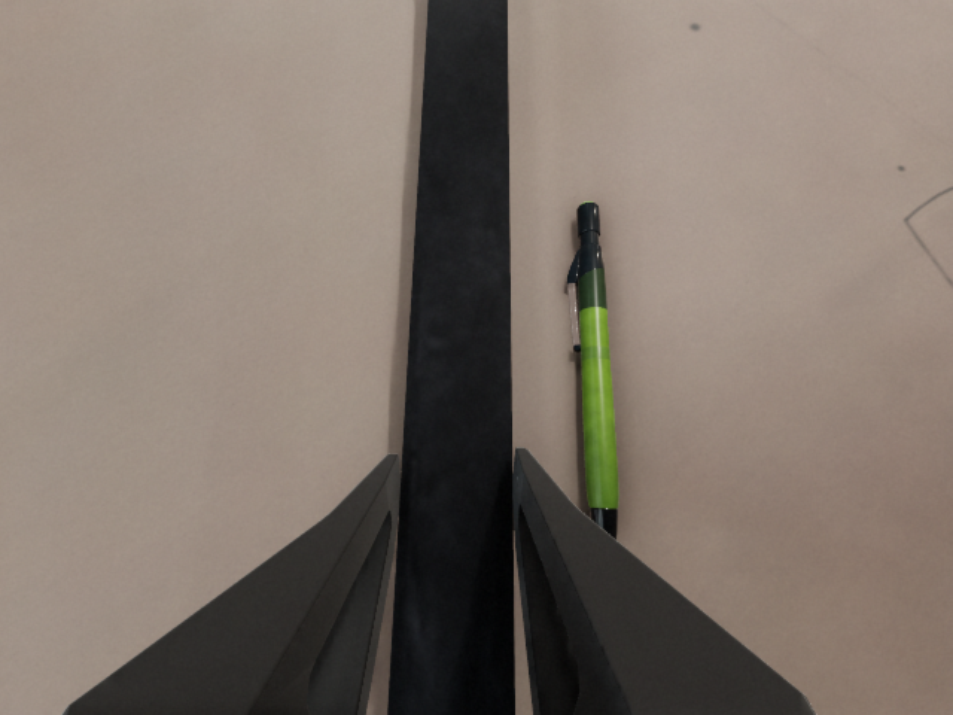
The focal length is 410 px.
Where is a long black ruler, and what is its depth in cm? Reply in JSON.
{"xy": [477, 639], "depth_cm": 10.7}
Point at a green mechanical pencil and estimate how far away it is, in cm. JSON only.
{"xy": [594, 404], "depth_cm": 15.6}
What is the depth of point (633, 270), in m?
0.184
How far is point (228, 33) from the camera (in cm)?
23.0
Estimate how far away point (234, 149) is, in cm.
20.7
